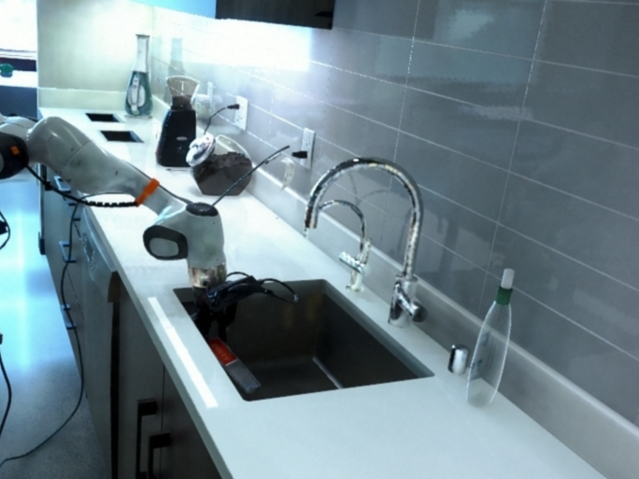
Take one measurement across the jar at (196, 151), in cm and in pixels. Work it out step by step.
Actual size ~ 12.6 cm
Opposite edges: (187, 161), (212, 136)
Size in pixels = sqrt((212 - 187)**2 + (161 - 136)**2) = 35 px
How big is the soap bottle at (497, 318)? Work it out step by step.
Actual size ~ 26.8 cm
Opposite edges: (478, 407), (508, 268)
Size in pixels = sqrt((508 - 478)**2 + (407 - 268)**2) = 142 px
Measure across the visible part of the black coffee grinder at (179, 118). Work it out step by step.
Actual size ~ 33.8 cm
Opposite edges: (172, 167), (185, 82)
Size in pixels = sqrt((185 - 172)**2 + (167 - 82)**2) = 86 px
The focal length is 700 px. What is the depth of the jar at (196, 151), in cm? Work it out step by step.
Depth = focal length * actual size / size in pixels = 700 * 12.6 / 35 = 252.0 cm
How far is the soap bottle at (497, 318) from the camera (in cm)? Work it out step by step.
Depth = focal length * actual size / size in pixels = 700 * 26.8 / 142 = 132.1 cm
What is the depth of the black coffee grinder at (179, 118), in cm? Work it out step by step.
Depth = focal length * actual size / size in pixels = 700 * 33.8 / 86 = 275.1 cm
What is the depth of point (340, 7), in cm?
191.9
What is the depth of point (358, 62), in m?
1.846
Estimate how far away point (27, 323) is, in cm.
329.9
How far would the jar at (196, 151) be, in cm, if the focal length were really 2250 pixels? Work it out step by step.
Depth = focal length * actual size / size in pixels = 2250 * 12.6 / 35 = 810.0 cm
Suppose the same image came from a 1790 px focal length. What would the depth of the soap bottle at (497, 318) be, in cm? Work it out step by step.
Depth = focal length * actual size / size in pixels = 1790 * 26.8 / 142 = 337.8 cm
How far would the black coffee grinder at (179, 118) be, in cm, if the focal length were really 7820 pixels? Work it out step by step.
Depth = focal length * actual size / size in pixels = 7820 * 33.8 / 86 = 3073.4 cm
